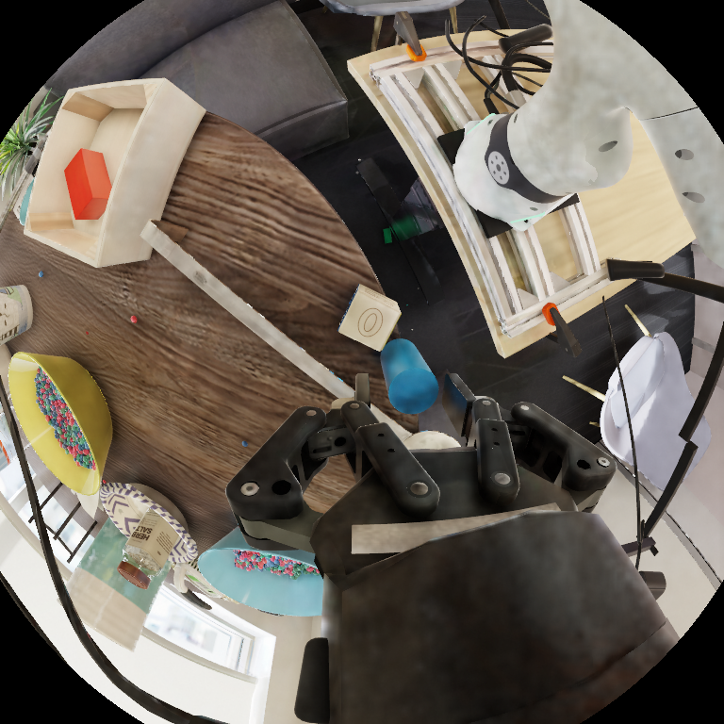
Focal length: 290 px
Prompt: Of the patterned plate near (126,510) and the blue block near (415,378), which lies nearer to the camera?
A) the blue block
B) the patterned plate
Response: A)

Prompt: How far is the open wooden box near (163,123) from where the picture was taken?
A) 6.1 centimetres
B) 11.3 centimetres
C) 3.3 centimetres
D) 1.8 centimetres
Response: B)

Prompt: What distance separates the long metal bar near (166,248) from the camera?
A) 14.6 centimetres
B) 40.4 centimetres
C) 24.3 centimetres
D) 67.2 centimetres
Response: A)

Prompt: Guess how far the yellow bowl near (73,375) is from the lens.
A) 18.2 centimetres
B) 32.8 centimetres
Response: A)

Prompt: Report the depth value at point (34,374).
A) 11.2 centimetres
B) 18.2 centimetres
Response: B)

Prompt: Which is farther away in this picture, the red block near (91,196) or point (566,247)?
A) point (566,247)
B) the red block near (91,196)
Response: A)

